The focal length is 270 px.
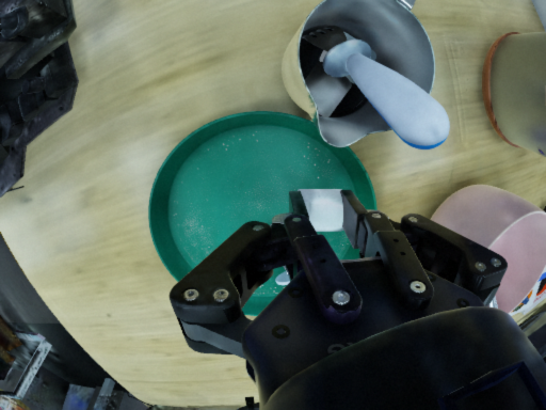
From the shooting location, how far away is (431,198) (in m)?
0.221

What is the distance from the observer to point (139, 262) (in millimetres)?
242

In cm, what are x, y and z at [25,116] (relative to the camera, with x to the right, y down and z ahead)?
(-19.9, -7.1, 14.1)

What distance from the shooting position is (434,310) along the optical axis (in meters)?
0.069

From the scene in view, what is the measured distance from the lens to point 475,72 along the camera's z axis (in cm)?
17.2

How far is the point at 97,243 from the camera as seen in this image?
0.766ft

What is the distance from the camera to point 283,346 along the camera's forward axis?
0.064 m

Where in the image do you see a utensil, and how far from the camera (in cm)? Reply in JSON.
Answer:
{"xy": [399, 109], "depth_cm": 9.4}

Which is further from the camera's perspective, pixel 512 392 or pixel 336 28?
pixel 336 28

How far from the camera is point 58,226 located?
0.225m

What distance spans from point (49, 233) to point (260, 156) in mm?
254

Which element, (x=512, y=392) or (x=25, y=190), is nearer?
(x=512, y=392)

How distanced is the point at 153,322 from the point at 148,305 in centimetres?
3.0

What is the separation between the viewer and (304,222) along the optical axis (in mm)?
121

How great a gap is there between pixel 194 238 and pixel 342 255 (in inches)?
5.28

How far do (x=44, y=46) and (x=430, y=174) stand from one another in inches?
12.04

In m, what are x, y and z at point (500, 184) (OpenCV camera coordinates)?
(0.247, -0.023, 0.217)
